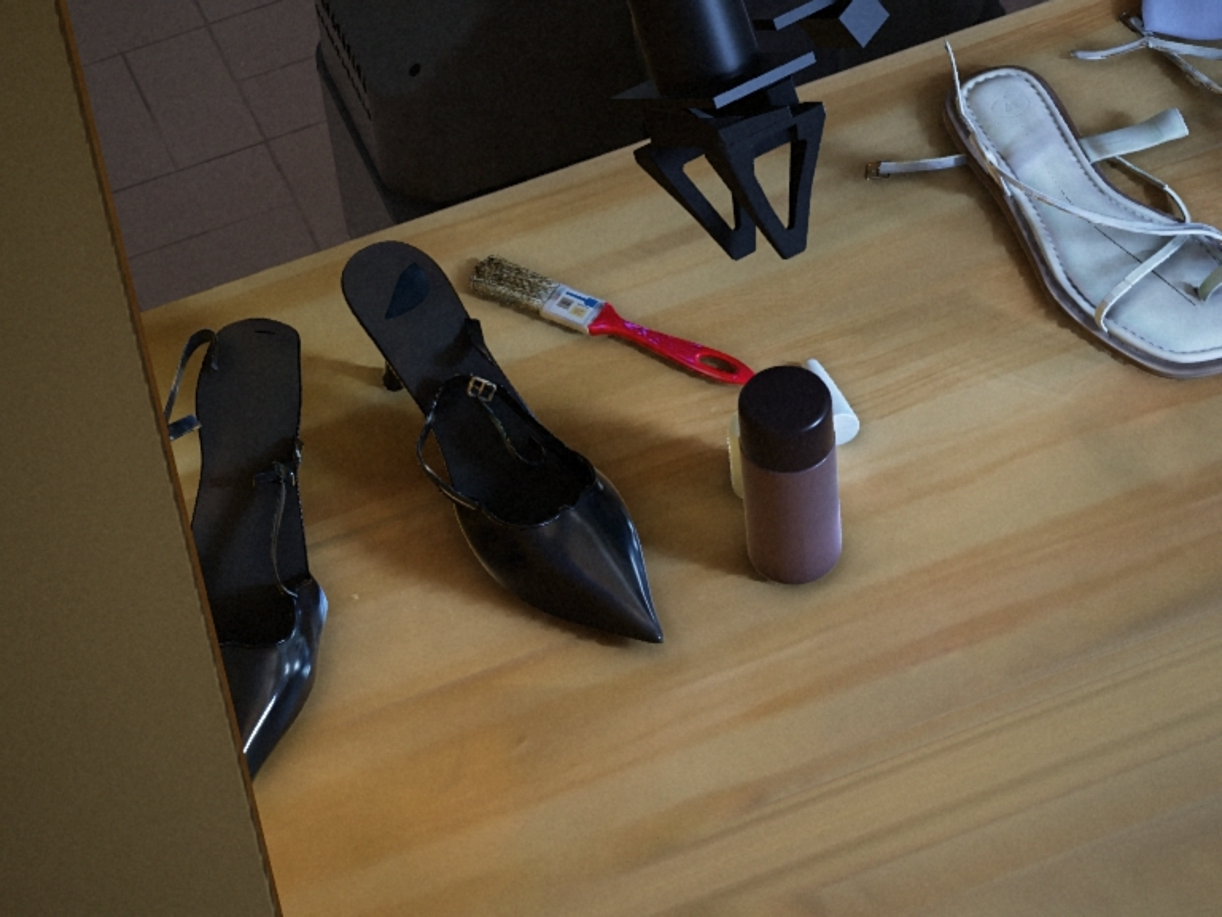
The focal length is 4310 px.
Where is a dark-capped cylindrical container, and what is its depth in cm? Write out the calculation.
Position in the image: (790, 515)
Edge pixels: (744, 512), (840, 505)
Size in the image = sqrt((840 - 744)**2 + (512 - 505)**2) = 96 px
True size ~ 4.9 cm
Depth = focal length * true size / size in the image = 4310 * 4.9 / 96 = 220.0 cm
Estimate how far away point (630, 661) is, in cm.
222.9
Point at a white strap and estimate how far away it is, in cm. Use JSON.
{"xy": [1113, 295], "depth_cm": 233.3}
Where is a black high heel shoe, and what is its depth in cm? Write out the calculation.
Position in the image: (600, 572)
Edge pixels: (343, 267), (638, 639)
Size in the image = sqrt((638 - 343)**2 + (639 - 267)**2) = 475 px
True size ~ 26.2 cm
Depth = focal length * true size / size in the image = 4310 * 26.2 / 475 = 237.7 cm
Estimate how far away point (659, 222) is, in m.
2.429
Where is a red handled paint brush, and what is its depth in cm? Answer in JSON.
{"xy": [535, 300], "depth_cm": 238.7}
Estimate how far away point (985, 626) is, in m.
2.226
